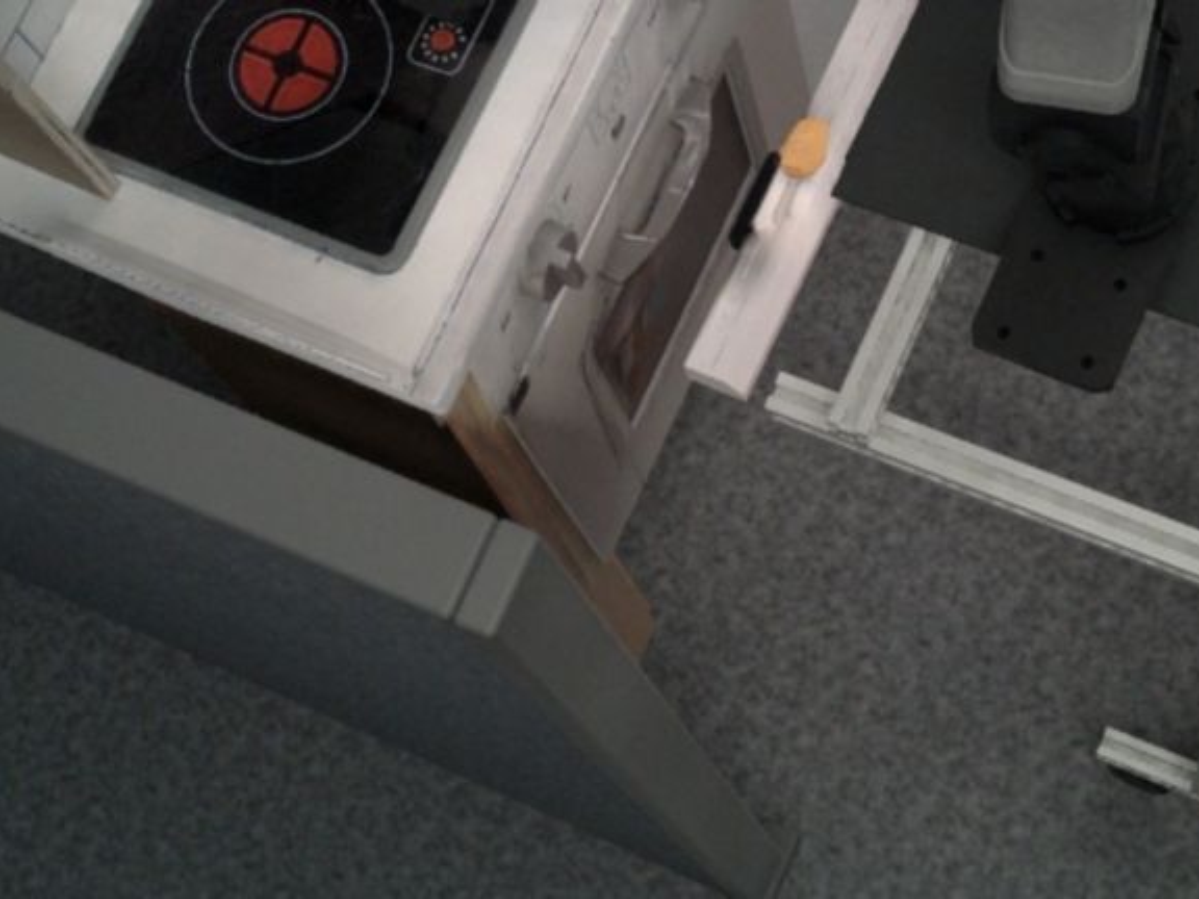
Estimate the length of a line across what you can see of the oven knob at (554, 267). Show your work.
Actual size ≈ 3.9 cm
Edge pixels: (540, 299), (572, 231)
Size in the image = √((572 − 540)² + (299 − 231)²) = 75 px
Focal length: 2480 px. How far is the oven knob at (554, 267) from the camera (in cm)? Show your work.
Distance from the camera = focal length × actual size / size in the image = 2480 × 3.9 / 75 = 129.0 cm
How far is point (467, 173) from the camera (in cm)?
122.2
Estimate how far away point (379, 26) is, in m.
1.251
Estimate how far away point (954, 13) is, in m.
1.192
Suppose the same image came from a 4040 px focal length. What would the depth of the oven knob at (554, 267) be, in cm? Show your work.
Distance from the camera = focal length × actual size / size in the image = 4040 × 3.9 / 75 = 210.1 cm
